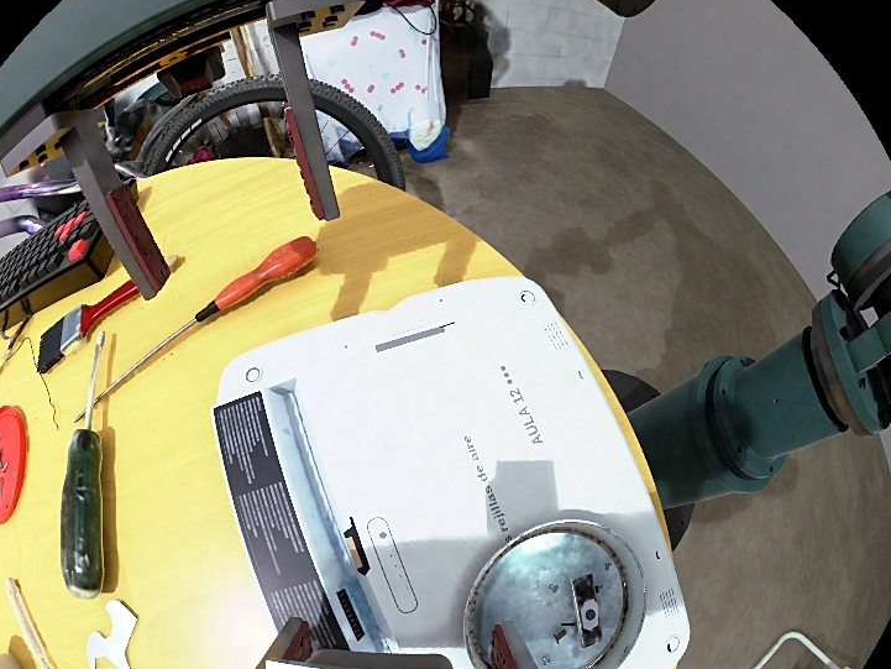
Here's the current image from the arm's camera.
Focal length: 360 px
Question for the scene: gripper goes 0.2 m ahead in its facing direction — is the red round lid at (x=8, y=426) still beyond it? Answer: No.
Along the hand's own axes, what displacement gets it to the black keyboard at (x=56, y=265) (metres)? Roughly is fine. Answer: Left 0.34 m, up 0.22 m, forward 0.09 m.
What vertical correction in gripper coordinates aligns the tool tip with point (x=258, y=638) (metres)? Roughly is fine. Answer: Down 0.04 m.
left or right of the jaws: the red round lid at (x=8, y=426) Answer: Left.
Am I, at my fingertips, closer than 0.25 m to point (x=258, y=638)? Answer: Yes.
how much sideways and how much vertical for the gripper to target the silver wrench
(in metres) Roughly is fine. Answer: Left 0.21 m, down 0.08 m.
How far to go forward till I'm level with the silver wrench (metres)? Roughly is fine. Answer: 0.03 m.
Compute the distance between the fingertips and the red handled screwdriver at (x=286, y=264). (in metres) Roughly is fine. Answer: 0.22 m.
